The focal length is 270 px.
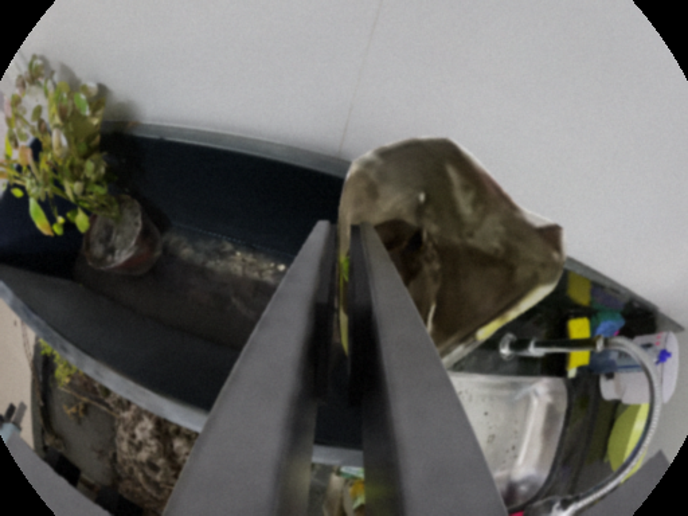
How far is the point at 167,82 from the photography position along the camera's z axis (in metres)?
0.148

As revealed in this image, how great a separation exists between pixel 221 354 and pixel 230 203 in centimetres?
17.7

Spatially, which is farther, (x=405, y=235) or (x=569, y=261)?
(x=569, y=261)

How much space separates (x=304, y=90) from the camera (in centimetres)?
15.4

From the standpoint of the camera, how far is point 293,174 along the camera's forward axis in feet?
0.698

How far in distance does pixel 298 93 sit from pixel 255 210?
5.76 inches

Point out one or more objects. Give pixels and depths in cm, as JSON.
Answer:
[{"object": "potted green succulent", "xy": [81, 159], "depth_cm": 15.1}, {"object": "chrome tap hose", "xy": [620, 341], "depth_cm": 18.1}]

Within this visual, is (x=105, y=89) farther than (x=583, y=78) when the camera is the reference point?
Yes

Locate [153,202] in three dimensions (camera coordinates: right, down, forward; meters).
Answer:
(-0.259, -0.076, 0.294)

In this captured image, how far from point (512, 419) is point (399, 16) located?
2.496ft

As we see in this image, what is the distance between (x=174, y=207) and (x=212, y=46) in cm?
23.7

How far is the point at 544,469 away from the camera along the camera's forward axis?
371 millimetres

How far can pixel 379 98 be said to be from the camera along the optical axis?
14.9 centimetres

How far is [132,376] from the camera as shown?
13.8 cm

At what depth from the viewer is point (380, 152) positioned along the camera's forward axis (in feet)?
0.240

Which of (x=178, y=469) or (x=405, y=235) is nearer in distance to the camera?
(x=405, y=235)

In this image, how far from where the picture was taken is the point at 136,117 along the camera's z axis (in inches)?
7.38

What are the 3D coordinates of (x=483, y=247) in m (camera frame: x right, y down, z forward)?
(0.064, -0.005, 0.111)
